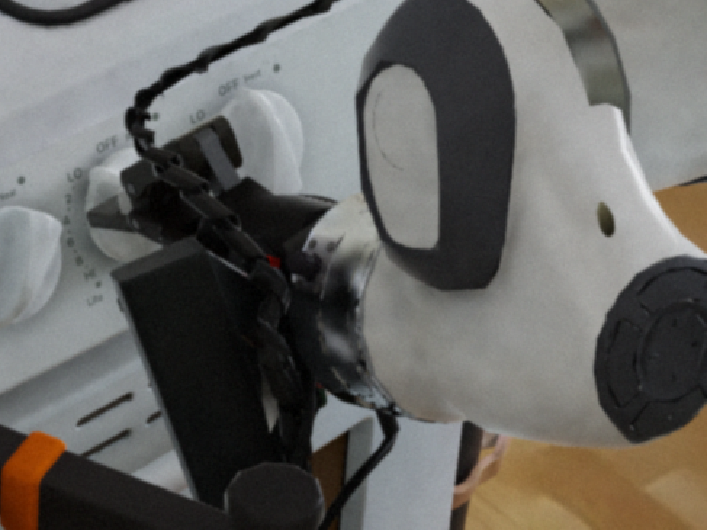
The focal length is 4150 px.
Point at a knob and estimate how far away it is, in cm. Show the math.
Location: (5, 292)
Opposite edges: (8, 325), (13, 206)
Size in the image = sqrt((13 - 8)^2 + (325 - 206)^2) = 119 px
Physical size: about 5.1 cm
Depth = focal length * physical size / size in the image = 4150 * 5.1 / 119 = 177.9 cm
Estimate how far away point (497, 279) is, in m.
1.516
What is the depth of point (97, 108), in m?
1.823
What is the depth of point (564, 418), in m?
1.509
